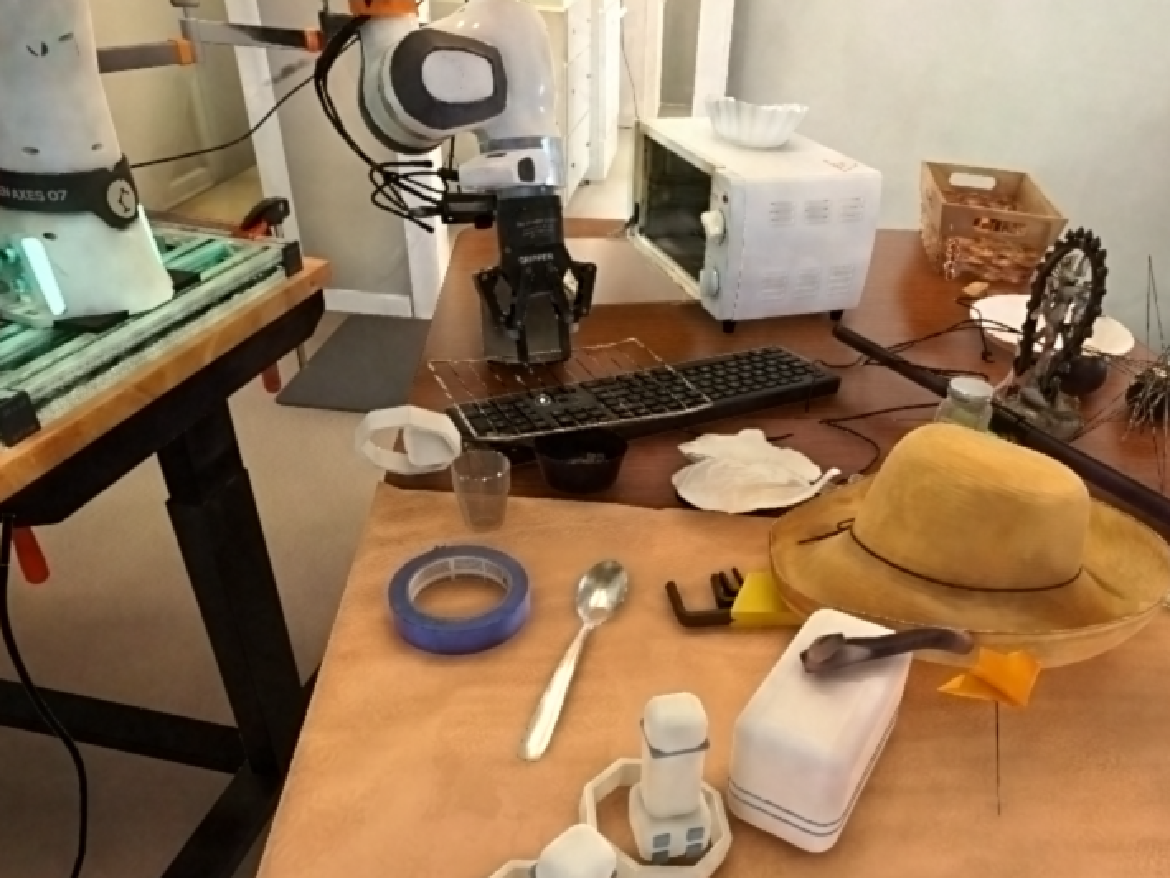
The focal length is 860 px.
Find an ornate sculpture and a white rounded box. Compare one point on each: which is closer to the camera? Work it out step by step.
Ornate sculpture: pixel (1050, 406), depth ≈ 99.4 cm
White rounded box: pixel (834, 745), depth ≈ 48.8 cm
Depths: 48.8 < 99.4
Answer: white rounded box
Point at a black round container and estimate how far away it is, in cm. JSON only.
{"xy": [550, 449], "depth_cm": 87.0}
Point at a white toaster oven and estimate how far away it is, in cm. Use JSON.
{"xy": [809, 213], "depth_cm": 112.3}
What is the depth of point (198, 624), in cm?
176.0
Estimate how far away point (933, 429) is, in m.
0.696
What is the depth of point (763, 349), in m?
1.114
